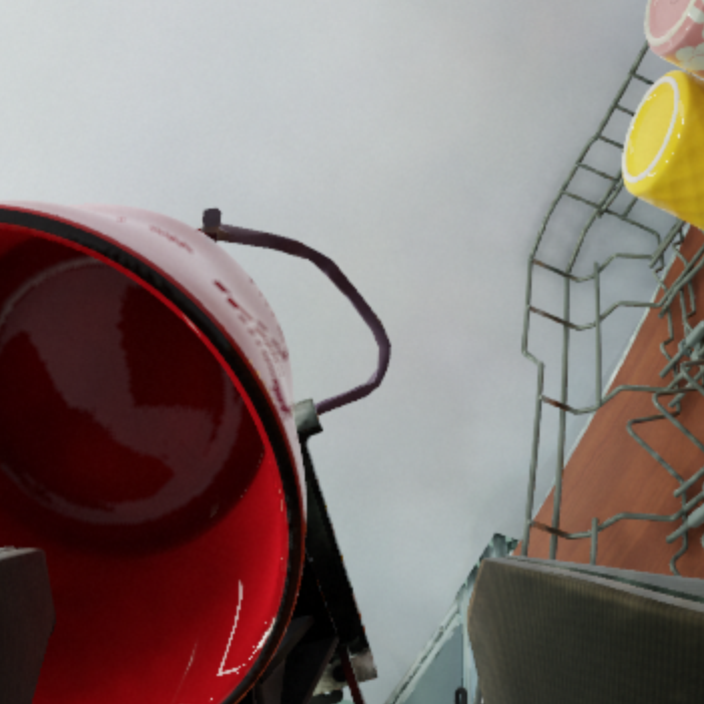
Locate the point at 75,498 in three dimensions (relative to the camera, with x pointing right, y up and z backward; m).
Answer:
(-0.067, -0.037, -0.178)

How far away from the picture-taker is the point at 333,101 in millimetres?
601

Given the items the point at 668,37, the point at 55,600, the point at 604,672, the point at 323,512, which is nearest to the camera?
the point at 604,672

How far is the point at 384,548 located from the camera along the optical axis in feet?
2.570

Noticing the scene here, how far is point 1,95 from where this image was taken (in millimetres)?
613

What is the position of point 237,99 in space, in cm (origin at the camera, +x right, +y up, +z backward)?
(-9.2, 20.8, -60.5)

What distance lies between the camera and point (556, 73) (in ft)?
1.894

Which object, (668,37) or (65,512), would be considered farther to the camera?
(668,37)

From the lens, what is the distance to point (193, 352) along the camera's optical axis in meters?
0.174

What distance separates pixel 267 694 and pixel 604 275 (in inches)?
21.85

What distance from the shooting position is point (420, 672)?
31.59 inches

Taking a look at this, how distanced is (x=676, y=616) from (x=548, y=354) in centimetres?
65.7

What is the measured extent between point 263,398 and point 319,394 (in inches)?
24.39

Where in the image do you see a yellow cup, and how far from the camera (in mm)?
(676, 143), 391 mm

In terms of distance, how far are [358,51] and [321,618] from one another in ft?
1.597

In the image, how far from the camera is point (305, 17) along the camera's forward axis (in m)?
0.573

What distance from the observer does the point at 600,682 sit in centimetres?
5.0

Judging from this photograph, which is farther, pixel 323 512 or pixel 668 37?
pixel 668 37
